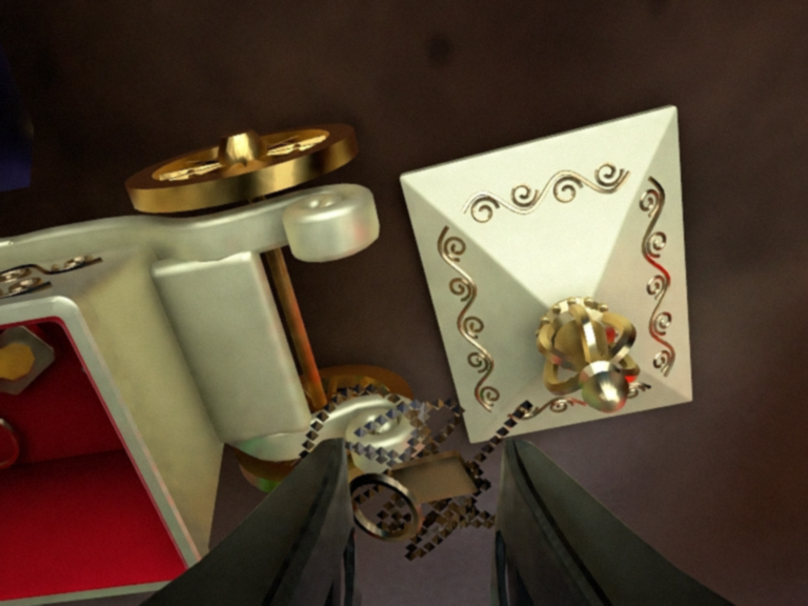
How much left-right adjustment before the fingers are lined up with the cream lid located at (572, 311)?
Right by 0.040 m.
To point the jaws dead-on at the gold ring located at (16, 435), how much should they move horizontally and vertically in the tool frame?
Left by 0.100 m / down by 0.035 m.
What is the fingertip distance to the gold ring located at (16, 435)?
Approximately 0.119 m.
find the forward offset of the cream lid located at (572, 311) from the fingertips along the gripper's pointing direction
Approximately 0.068 m.
